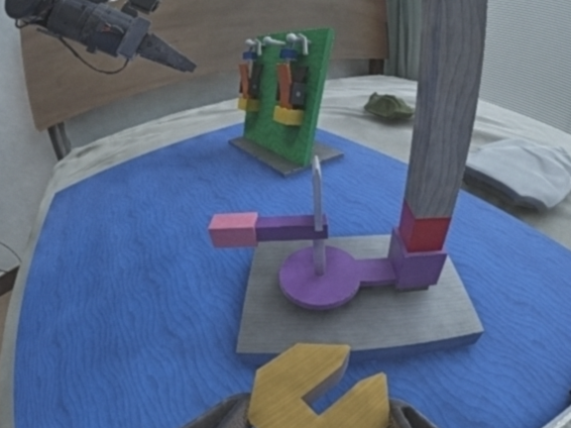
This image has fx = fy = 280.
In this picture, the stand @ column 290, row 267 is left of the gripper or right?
Left.

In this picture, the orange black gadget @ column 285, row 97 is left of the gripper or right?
Left.

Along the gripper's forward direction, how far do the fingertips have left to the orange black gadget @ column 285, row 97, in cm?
21.4cm.

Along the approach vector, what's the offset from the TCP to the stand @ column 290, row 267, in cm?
9.5cm.

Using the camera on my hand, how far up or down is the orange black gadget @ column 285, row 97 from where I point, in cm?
24.1cm up.

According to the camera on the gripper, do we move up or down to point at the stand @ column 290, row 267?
Up.

